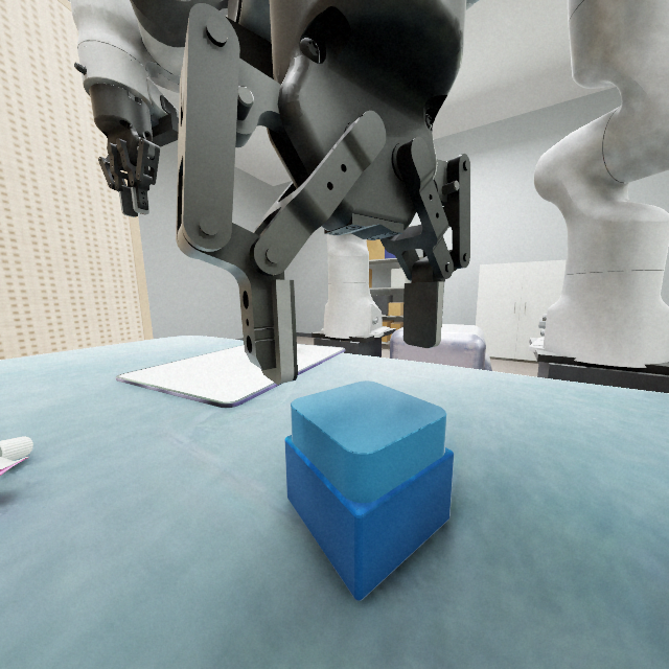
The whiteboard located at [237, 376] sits 34.8 centimeters from the camera.
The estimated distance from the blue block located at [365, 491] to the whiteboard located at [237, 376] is 29.3 centimeters.
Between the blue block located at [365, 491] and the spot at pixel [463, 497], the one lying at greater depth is the spot at pixel [463, 497].
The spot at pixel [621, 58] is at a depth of 33.1 centimeters.
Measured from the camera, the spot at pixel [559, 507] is 13.7 centimeters away.
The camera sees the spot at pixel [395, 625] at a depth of 8.9 centimeters.
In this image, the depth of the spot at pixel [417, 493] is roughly 10.8 centimeters.
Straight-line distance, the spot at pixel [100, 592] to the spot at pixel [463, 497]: 17.2 centimeters.
